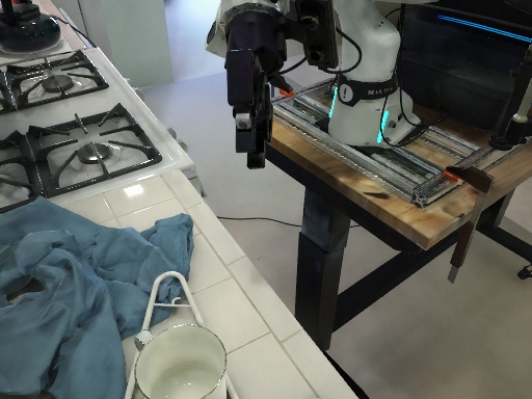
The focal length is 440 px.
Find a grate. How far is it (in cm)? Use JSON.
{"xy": [15, 136], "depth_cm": 94.3}
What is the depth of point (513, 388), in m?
1.474
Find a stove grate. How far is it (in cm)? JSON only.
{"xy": [32, 137], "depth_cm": 96.1}
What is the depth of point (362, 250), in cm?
197.3
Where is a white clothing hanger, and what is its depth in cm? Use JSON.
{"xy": [183, 281], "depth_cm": 61.1}
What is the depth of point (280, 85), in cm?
114.2
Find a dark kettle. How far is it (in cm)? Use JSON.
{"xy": [16, 34], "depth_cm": 128.4}
